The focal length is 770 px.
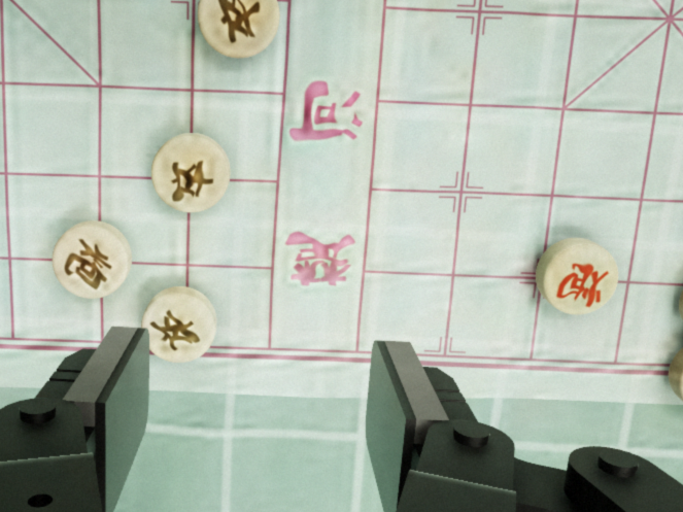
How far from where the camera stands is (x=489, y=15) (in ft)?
0.824

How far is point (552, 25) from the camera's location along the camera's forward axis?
0.832 ft

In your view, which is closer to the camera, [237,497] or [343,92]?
[343,92]

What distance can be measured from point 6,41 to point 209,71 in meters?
0.065

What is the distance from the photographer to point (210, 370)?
27.2 cm

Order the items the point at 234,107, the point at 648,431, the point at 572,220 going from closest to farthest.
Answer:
the point at 234,107, the point at 572,220, the point at 648,431

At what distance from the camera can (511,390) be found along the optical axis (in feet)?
0.933

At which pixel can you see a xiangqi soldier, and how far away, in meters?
(175, 175), 0.242 meters

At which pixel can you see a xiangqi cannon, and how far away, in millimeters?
(586, 279), 264 millimeters

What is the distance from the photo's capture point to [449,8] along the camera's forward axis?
0.249m

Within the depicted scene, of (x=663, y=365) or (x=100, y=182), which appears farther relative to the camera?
(x=663, y=365)

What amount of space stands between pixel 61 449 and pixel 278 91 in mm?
173

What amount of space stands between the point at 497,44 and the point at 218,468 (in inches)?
6.96

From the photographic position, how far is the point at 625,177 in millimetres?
268

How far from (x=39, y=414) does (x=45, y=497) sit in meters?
0.027

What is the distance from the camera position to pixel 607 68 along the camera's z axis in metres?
0.259

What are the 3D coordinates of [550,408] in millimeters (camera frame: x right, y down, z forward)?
(75, 55, 289)

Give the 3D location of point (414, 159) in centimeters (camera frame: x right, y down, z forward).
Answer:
(2.4, -3.2, 26.0)

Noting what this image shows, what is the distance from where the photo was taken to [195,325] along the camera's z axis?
0.838 ft
